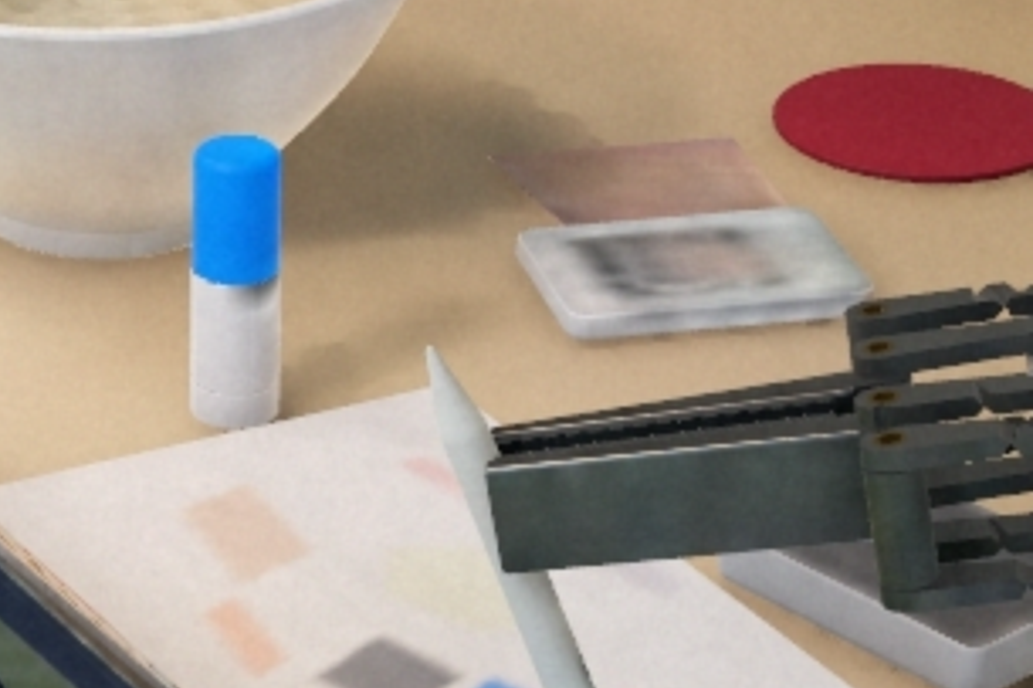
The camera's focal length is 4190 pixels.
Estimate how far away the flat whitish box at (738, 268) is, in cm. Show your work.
Real span ≈ 9.5 cm
Opposite edges: (535, 286), (852, 258)
Apparent span = √((852 - 535)² + (286 - 258)²) = 318 px
Distance = focal length · real span / apparent span = 4190 · 9.5 / 318 = 125.2 cm
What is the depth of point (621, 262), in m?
1.24
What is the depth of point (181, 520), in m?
1.11
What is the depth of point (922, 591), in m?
0.73
